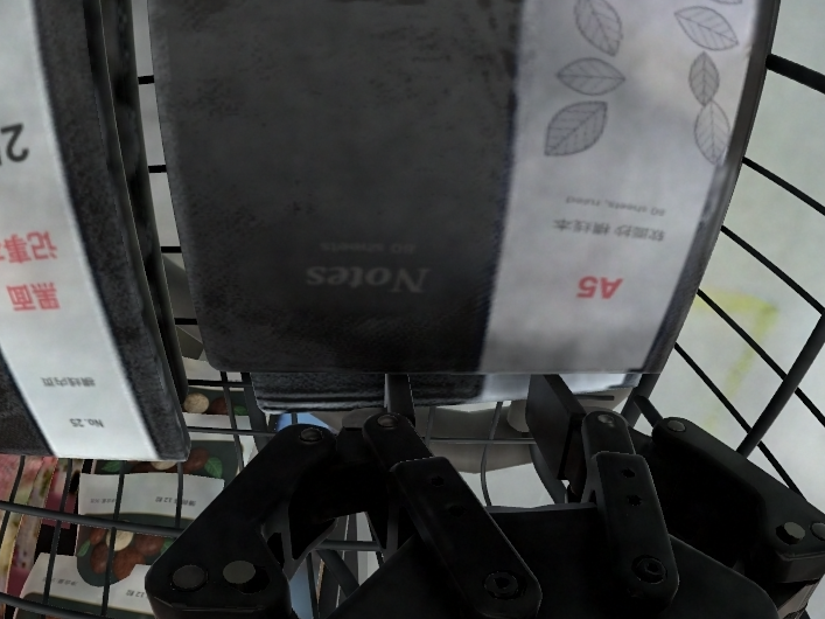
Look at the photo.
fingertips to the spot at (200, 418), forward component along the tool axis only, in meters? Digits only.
0.23
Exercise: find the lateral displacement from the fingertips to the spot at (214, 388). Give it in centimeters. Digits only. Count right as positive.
-18
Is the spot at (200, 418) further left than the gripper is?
Yes.
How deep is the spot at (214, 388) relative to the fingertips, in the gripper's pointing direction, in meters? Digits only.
0.27
